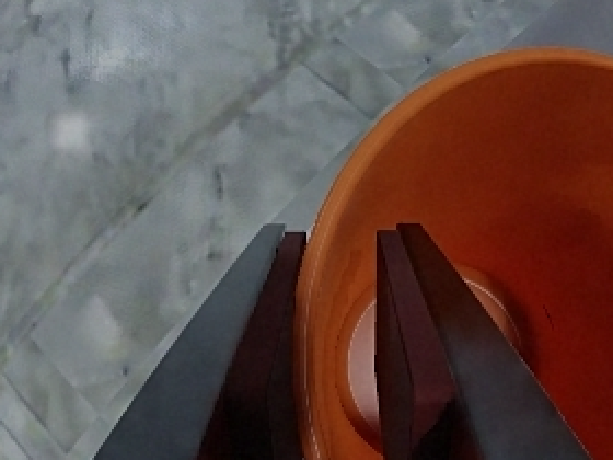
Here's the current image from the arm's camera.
**Question:** Let me know the depth of point 557,268.
[1] 5.4 centimetres [2] 11.9 centimetres [3] 2.5 centimetres
**Answer:** [2] 11.9 centimetres

**Question:** Give the range difference of point 565,342 relative to point 495,182.
[1] 0.7 centimetres [2] 1.4 centimetres [3] 2.8 centimetres [4] 0.3 centimetres
**Answer:** [3] 2.8 centimetres

**Question:** Ranking point 454,209 and point 184,439 by distance from the camera, which comes out farther?
[1] point 184,439 [2] point 454,209
**Answer:** [2] point 454,209

**Question:** Point 509,334 is how far from the camera?
[1] 14.7 centimetres [2] 119.0 centimetres [3] 59.3 centimetres [4] 29.5 centimetres
**Answer:** [1] 14.7 centimetres

**Question:** distance camera point 500,299
[1] 15.0 centimetres [2] 22.3 centimetres [3] 10.1 centimetres
**Answer:** [1] 15.0 centimetres

**Question:** What's the distance between point 500,299 and point 509,334? Measure in centimeters.
**Answer:** 1.2 centimetres.

**Question:** Let me check the distance from point 495,182 to point 184,439.
[1] 4.7 centimetres [2] 8.7 centimetres [3] 2.5 centimetres
**Answer:** [2] 8.7 centimetres

